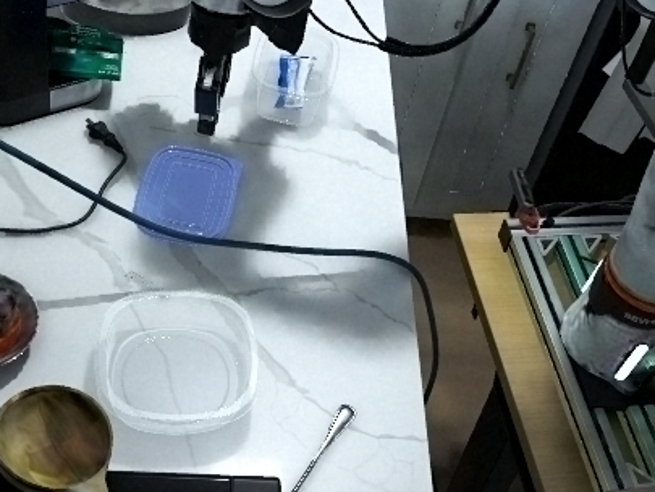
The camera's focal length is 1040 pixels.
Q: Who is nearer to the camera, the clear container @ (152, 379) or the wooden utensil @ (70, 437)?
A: The wooden utensil.
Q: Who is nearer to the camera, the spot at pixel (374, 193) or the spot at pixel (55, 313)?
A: The spot at pixel (55, 313).
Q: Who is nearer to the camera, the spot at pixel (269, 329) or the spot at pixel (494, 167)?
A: The spot at pixel (269, 329).
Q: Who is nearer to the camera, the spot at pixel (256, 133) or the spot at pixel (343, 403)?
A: The spot at pixel (343, 403).
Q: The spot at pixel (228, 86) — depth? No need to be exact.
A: 1.5m.
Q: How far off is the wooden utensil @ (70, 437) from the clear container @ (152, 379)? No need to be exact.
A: 0.4m.
